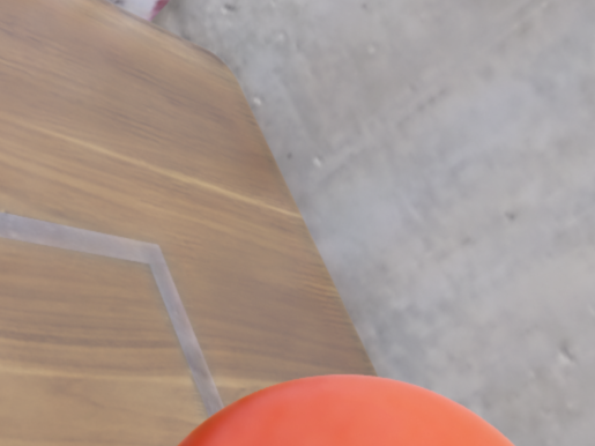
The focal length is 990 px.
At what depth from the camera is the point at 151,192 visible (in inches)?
26.57

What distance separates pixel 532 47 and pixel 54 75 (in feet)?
1.167

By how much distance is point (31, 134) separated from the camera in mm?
603

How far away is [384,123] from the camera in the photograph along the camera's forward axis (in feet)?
2.700

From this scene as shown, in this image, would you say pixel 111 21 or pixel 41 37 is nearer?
pixel 41 37

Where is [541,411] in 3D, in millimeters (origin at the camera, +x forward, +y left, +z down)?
(708, -173, 134)

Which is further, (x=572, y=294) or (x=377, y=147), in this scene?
(x=377, y=147)

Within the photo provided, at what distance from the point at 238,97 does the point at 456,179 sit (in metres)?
0.225

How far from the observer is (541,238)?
73.2 cm

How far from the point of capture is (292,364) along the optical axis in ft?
2.254

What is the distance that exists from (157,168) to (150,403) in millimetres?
213

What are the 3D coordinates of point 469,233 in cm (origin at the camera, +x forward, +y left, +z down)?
(76.3, -13.1, 0.9)

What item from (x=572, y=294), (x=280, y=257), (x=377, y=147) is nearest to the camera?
(x=572, y=294)

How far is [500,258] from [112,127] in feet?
0.986

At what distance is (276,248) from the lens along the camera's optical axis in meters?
0.774

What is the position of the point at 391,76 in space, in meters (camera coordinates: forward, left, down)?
(0.828, -0.077, -0.120)

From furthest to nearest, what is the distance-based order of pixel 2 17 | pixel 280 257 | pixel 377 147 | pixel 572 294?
1. pixel 377 147
2. pixel 280 257
3. pixel 572 294
4. pixel 2 17

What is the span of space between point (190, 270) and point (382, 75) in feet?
0.902

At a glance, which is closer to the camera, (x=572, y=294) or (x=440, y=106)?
(x=572, y=294)

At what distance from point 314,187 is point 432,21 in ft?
0.547

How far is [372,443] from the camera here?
10.0 cm

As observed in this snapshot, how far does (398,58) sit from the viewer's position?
0.827 m

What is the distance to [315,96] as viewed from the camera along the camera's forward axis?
0.866 m
